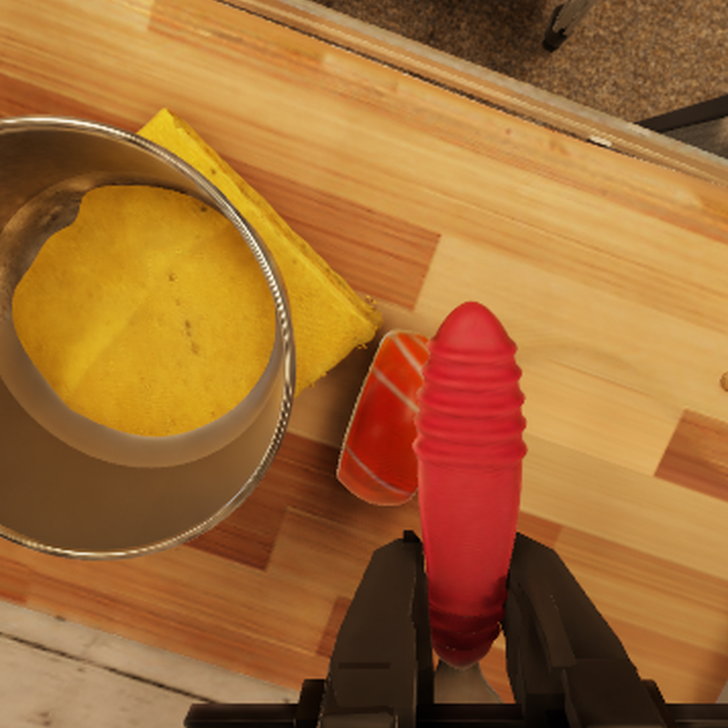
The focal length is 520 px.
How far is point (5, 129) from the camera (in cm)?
12.6
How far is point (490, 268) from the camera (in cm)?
18.5
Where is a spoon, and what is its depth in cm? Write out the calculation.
Location: (459, 396)
Edges: (420, 502), (520, 502)
Apparent span = 520 - 420 = 100 px
Physical span ≈ 2.1 cm
Depth = focal length × physical span / apparent span = 520 × 2.1 / 100 = 10.9 cm
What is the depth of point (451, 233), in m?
0.183
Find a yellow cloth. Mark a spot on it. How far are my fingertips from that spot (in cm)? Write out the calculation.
Where the fingertips would meet: pixel (462, 582), depth ≈ 12.6 cm
Yellow cloth: pixel (96, 310), depth ≈ 17.8 cm
Forward = object depth - fingertip depth = 17.8 - 12.6 = 5.2 cm
Right of the fingertips ≈ -12.0 cm
Down from the fingertips ≈ -6.4 cm
Total distance = √(forward² + right² + down²) = √(5.2² + (-12.0)² + (-6.4)²) = 14.6 cm
